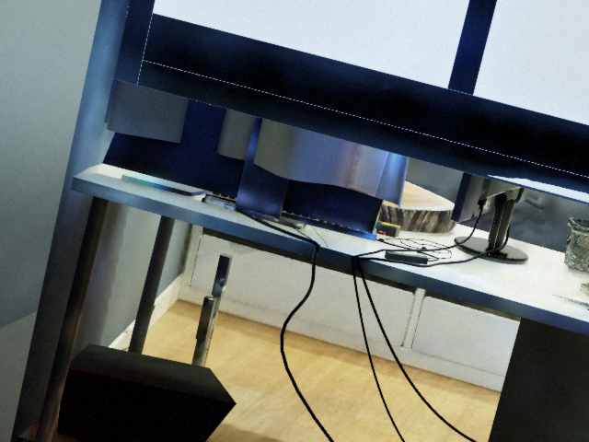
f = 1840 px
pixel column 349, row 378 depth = 5.93 m
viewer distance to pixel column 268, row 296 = 6.29 m
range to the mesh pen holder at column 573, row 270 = 4.60 m
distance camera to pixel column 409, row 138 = 4.13 m
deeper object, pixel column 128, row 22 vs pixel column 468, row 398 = Pixel column 468, row 398
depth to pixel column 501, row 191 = 4.49 m
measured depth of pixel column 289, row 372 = 4.28 m
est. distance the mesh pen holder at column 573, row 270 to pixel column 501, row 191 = 0.30 m
